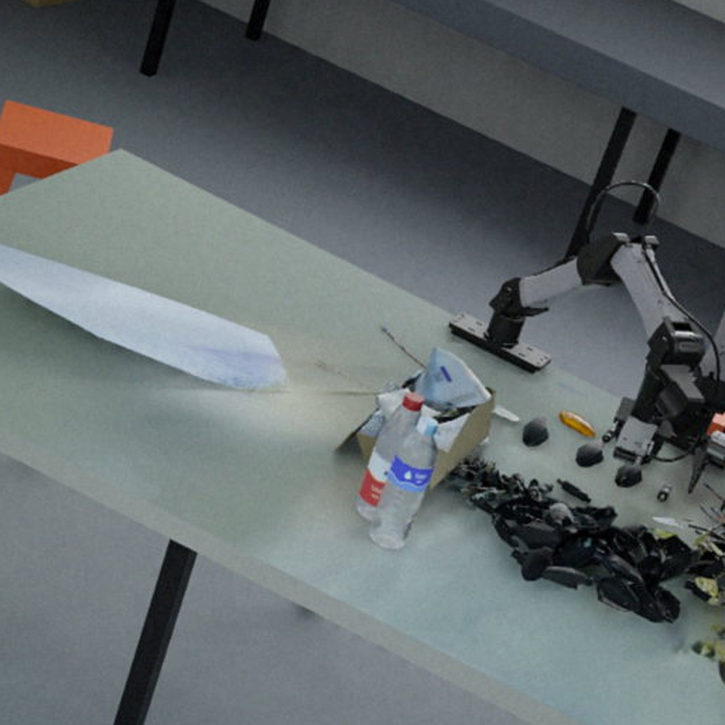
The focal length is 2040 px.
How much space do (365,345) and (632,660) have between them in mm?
911

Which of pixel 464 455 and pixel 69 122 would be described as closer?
pixel 464 455

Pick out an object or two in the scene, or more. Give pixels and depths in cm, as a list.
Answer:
- clear water bottle [400, 500]: 311.1 cm

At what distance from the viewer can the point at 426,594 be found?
3.085 m

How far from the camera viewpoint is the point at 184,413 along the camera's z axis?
3342 millimetres

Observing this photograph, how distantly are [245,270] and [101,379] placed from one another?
591 millimetres

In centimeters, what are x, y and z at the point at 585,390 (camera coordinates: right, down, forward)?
(42.4, 5.4, 385.8)

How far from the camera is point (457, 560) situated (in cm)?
319.6

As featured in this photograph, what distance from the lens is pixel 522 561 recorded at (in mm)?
3222

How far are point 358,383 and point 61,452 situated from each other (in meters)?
0.670

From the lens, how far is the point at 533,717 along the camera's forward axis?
9.649ft

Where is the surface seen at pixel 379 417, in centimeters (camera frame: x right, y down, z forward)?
(2.8, 9.0, 332.2)

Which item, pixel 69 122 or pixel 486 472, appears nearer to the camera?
pixel 486 472

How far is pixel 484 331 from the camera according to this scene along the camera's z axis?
12.802 feet

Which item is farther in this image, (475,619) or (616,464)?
(616,464)

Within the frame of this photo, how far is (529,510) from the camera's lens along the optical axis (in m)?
3.302

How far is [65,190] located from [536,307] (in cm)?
94.0

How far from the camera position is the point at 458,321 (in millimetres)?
3907
